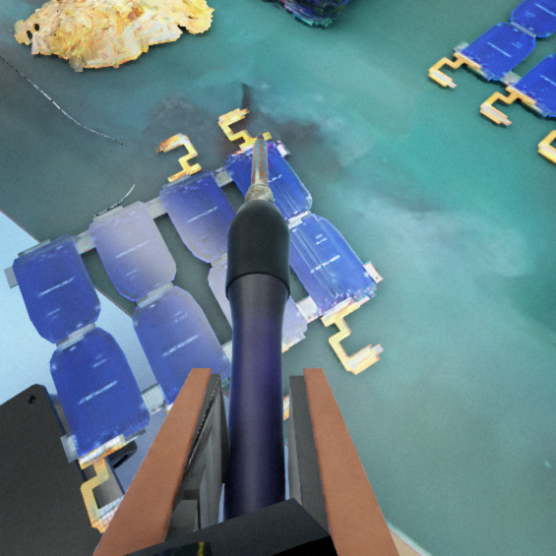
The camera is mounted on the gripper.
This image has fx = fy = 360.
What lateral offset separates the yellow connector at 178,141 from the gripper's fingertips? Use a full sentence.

The sideways correction needed to align the end effector with the yellow connector at 178,141 is 53 mm left.

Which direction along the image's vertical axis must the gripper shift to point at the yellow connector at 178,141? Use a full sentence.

Judging by the wrist camera, the tool tip reaches alignment with the yellow connector at 178,141 by moving up.

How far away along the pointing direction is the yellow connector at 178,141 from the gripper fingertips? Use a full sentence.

For the fingertips to be even with the yellow connector at 178,141, the arm must advance 168 mm.

